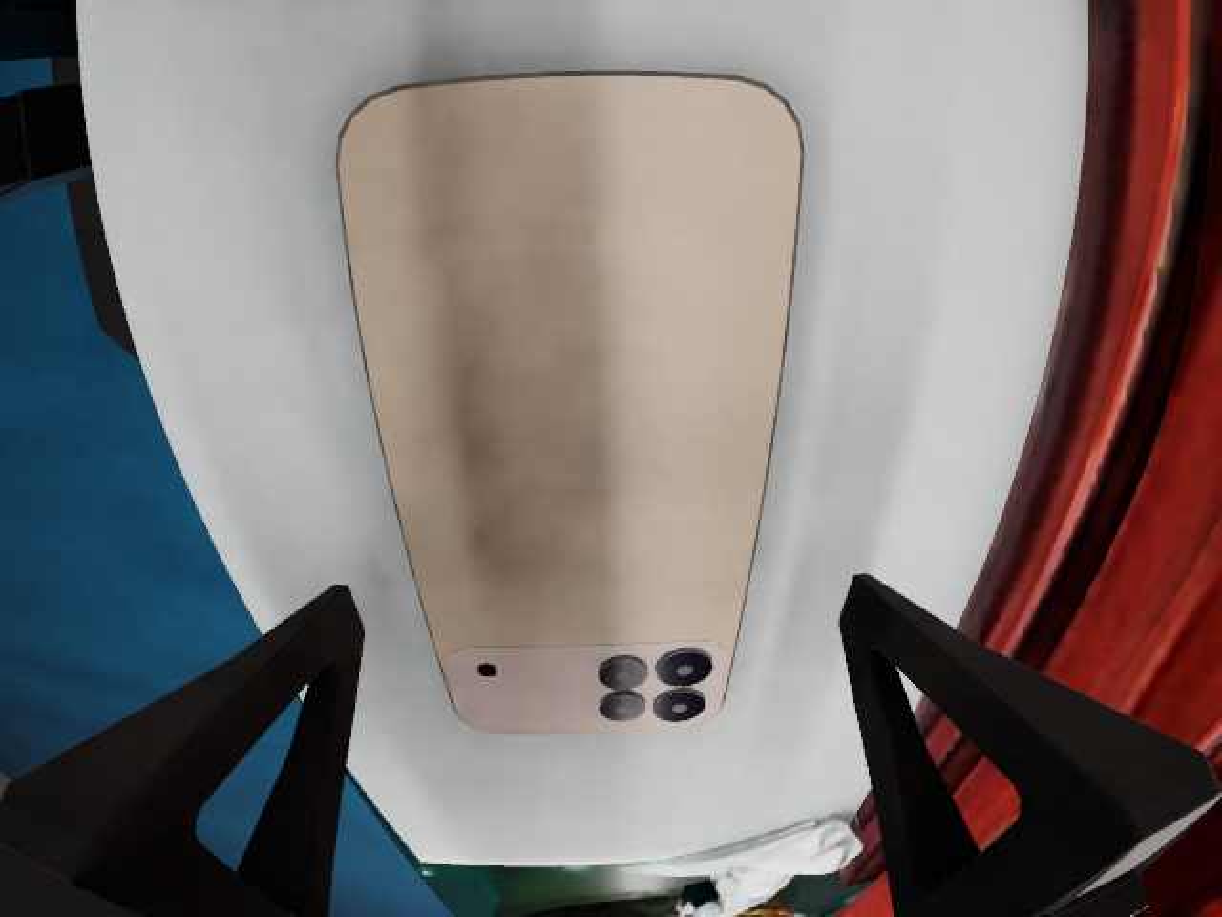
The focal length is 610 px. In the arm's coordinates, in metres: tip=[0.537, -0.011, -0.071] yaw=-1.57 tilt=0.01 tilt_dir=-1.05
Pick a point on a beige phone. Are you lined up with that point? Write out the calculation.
Beige phone: pixel (541, 470)
Spot straight below the gripper: (599, 546)
Offset right in the image ≈ -0.011 m
Offset up in the image ≈ 0.019 m
Image right, in the arm's axes = (cos(yaw), sin(yaw)) = (cos(-1.57), sin(-1.57)) = (0.001, -1.000)
Image up, in the arm's axes = (-sin(yaw), cos(yaw)) = (1.000, 0.001)
Move = offset right · image right + offset up · image up = -0.011 · (0.001, -1.000) + 0.019 · (1.000, 0.001) = (0.019, 0.011) m
Target = tip + move = (0.537, -0.011) + (0.019, 0.011) = (0.556, 0.000) m
Length of the move = √(0.019² + 0.011²) = 0.022 m
Lined up (within 0.02 m)? 0.022 ≥ 0.02, so no
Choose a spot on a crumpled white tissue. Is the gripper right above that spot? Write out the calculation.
Crumpled white tissue: pixel (749, 874)
Spot straight below the gripper: (599, 546)
Offset right in the image ≈ 0.074 m
Offset up in the image ≈ -0.237 m
Image right, in the arm's axes = (cos(yaw), sin(yaw)) = (cos(-1.57), sin(-1.57)) = (0.001, -1.000)
Image up, in the arm's axes = (-sin(yaw), cos(yaw)) = (1.000, 0.001)
Move = offset right · image right + offset up · image up = 0.074 · (0.001, -1.000) + (-0.237) · (1.000, 0.001) = (-0.237, -0.074) m
Target = tip + move = (0.537, -0.011) + (-0.237, -0.074) = (0.300, -0.085) m
Length of the move = √((-0.237)² + (-0.074)²) = 0.248 m
Lined up (within 0.02 m)? 0.248 ≥ 0.02, so no
